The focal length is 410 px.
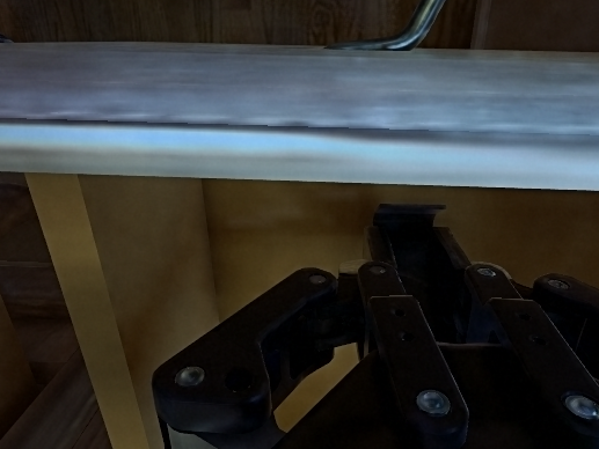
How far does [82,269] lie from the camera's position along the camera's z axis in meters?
0.114

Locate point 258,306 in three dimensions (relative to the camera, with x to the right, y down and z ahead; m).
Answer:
(-0.010, 0.021, 0.105)

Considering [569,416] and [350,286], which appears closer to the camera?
[569,416]

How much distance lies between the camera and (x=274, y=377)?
0.107 meters

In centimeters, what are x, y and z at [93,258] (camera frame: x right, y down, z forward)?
(-5.4, 0.9, 11.2)

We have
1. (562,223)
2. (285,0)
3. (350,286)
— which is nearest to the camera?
(350,286)

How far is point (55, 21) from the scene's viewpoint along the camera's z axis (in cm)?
89.5

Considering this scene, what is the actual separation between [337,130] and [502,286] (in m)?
0.075

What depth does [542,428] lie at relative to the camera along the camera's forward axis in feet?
0.229

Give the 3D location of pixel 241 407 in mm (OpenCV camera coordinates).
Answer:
(-11, 34, 76)

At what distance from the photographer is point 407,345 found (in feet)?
0.269

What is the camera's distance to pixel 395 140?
0.217 ft

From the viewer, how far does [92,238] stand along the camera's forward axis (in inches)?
4.32

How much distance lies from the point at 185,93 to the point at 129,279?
0.077 m

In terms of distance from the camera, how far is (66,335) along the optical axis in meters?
0.291

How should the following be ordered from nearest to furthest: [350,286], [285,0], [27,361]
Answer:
[350,286]
[27,361]
[285,0]

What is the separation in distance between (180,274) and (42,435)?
13.1 centimetres

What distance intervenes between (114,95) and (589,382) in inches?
3.81

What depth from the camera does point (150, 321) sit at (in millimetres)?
142

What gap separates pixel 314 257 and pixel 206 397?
13.0 cm

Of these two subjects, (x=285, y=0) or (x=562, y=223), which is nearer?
(x=562, y=223)

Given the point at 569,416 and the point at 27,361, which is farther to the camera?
the point at 27,361

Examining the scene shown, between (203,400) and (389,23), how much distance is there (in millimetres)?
892
